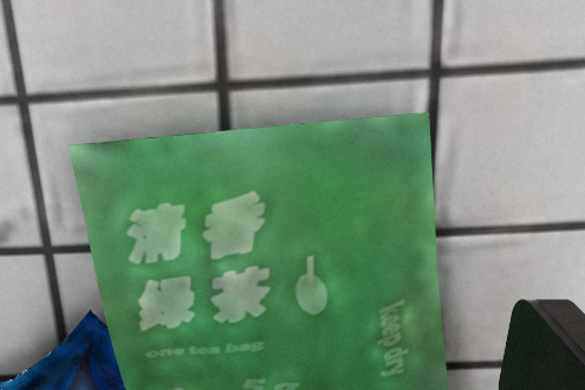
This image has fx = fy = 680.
1. Are my finger tips less than 7cm off from the green flat packet located at <331, 245>?
Yes
2. Please report the left/right offset of the point at <221, 258> from the gripper. Measure in centimeters. Positive means right.
-0.3
3. Along the approach direction, how far must the gripper still advance to reach the point at <428, 388> (centimeters)?
4.2
4. How far left or right, up or down, and forward or back must the fingertips move to reach the point at <270, 112> (centimeters)? Count right and up and forward as positive.
(0.8, 2.5, 5.2)
5. Are the gripper and the point at <428, 388> aligned to within 4cm?
No
6. How far ahead of the fingertips is the point at <221, 258>, measured along the gripper's pointing direction (centimeters)?
3.8
